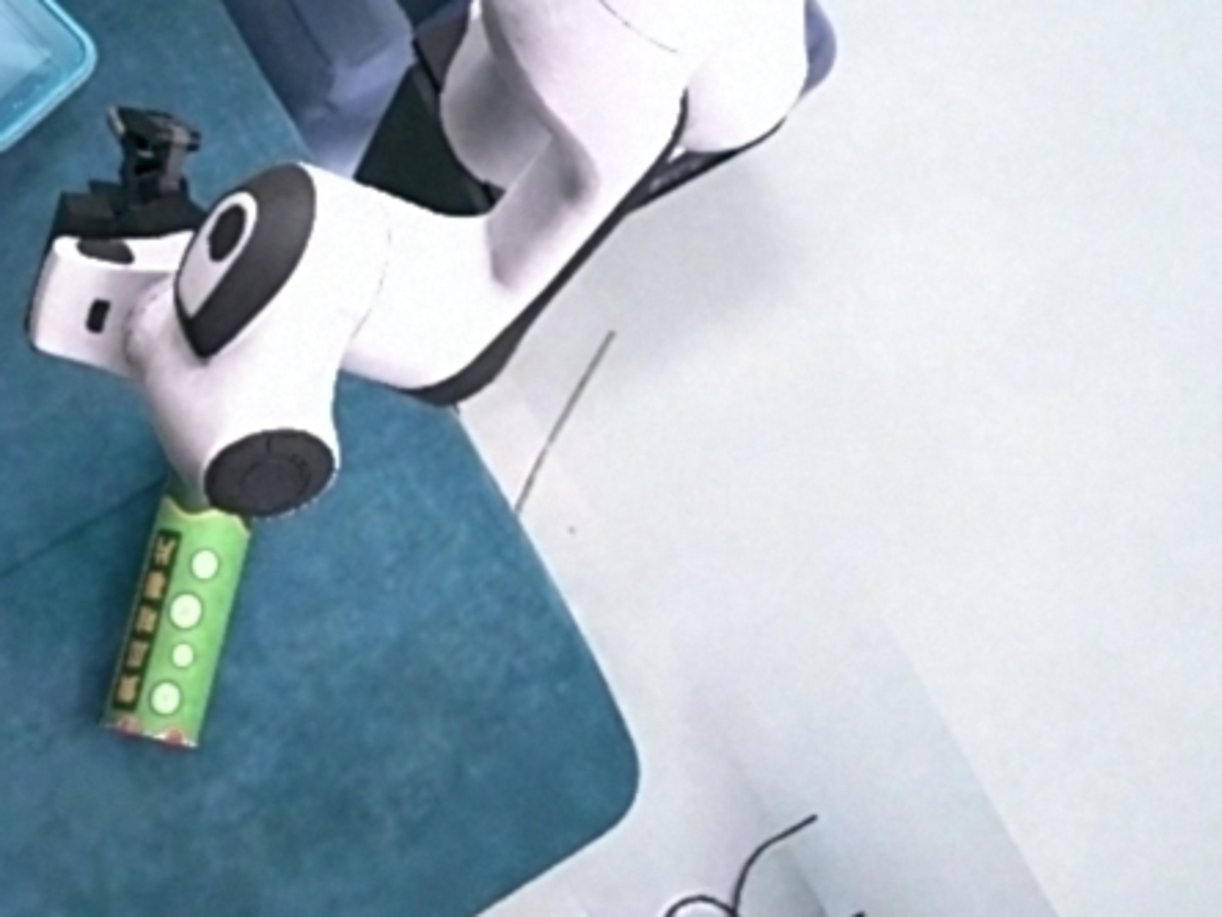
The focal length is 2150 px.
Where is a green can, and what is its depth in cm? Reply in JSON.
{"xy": [194, 596], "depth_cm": 144.4}
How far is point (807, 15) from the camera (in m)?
2.057
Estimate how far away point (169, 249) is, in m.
1.189
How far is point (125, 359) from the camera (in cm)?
119.5
